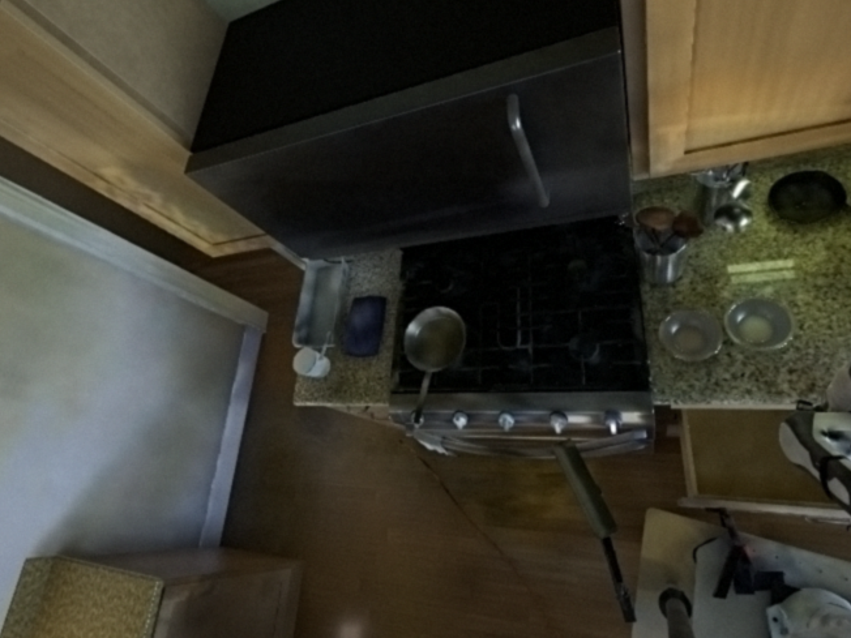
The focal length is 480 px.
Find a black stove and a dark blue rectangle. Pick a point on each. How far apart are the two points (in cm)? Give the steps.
Black stove: pixel (401, 299), depth ≈ 165.7 cm
Dark blue rectangle: pixel (355, 335), depth ≈ 167.7 cm
Offset across the image ≈ 20.6 cm
Depth offset = 167.7 - 165.7 = 2.0 cm
Distance = sqrt(offset across the image^2 + depth offset^2) = sqrt(20.6^2 + 2.0^2) = 20.7 cm
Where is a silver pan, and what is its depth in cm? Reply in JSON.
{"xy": [435, 328], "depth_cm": 154.0}
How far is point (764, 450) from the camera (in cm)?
144.4
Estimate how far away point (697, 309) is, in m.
1.218
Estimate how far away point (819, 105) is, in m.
0.740
